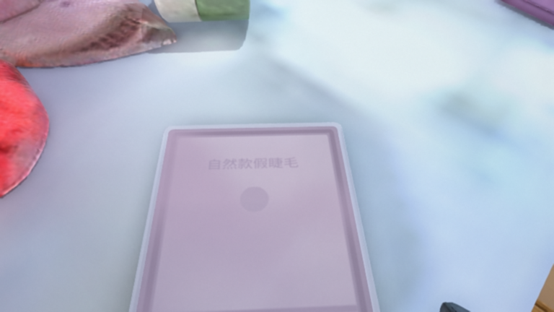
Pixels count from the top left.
(1) Guess how far the spot at column 32, row 125 is from the lens. Spell it out.
Solution: One hundred fifty millimetres
(2) How far from the spot at column 539, row 303 is the spot at column 20, row 97? Spell it out.
Solution: Two hundred eighty-seven millimetres
(3) What distance separates the spot at column 20, row 97 from the camera? Spell it out.
Solution: One hundred fifty-six millimetres
